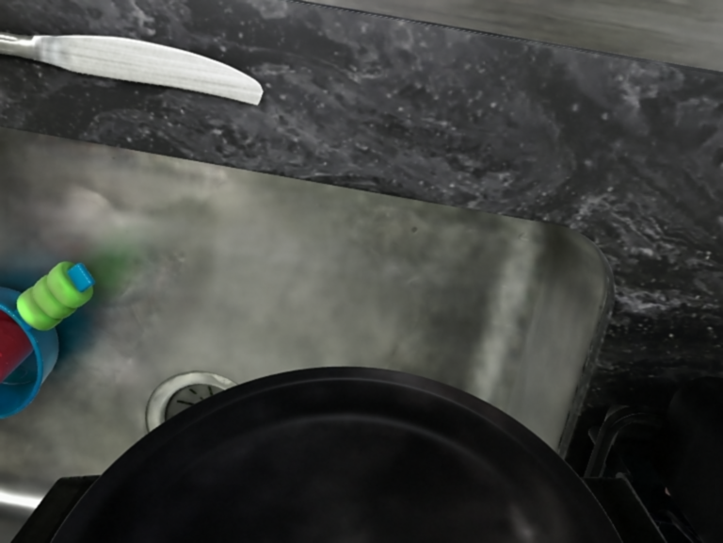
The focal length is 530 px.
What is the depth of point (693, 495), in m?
0.22
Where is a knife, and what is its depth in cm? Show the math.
Pixel: (190, 74)
Opposite edges: (128, 80), (135, 39)
Apparent size = √((135 - 128)² + (80 - 39)²) = 42 px
True size ≈ 2.0 cm
Depth = focal length × true size / apparent size = 530 × 2.0 / 42 = 25.2 cm
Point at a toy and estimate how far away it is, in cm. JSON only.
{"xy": [29, 311], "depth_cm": 42.4}
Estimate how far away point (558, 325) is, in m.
0.36
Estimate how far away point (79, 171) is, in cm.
44.0
